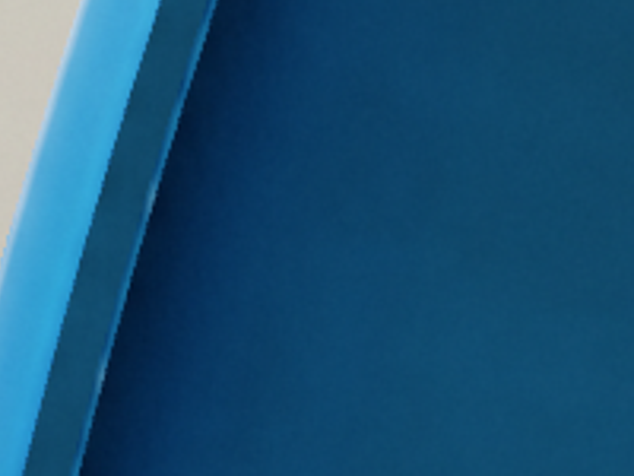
the spot at <527, 128> camera range ... 68.4 cm
the spot at <77, 417> distance from viewpoint ... 67.2 cm
sensor-to-spot at <220, 109> distance ... 69.6 cm
range to the spot at <14, 360> ... 68.0 cm
range to the spot at <96, 125> ... 67.8 cm
